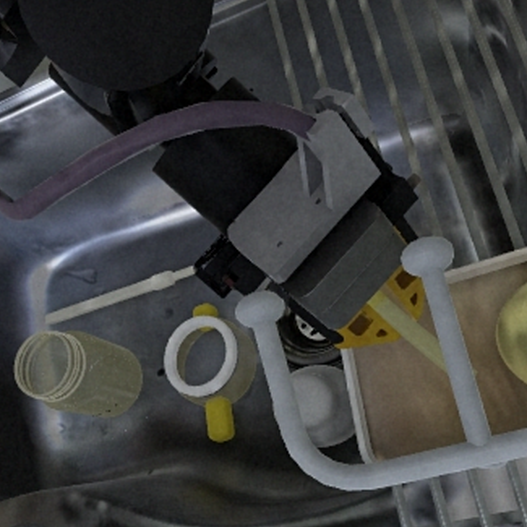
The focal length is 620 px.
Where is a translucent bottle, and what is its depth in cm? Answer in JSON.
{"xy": [73, 370], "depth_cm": 52.9}
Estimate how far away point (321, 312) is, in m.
0.211
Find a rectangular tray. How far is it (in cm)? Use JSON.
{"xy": [399, 394], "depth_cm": 33.1}
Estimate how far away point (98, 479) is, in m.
0.609
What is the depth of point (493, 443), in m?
0.141
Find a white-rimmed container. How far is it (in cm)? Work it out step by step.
Location: (221, 432)
Edges: (182, 395), (252, 345)
Size in pixels = √((252 - 182)² + (395 - 345)²) = 86 px
Real size ≈ 8.1 cm
Depth = focal length · real size / size in pixels = 620 · 8.1 / 86 = 58.4 cm
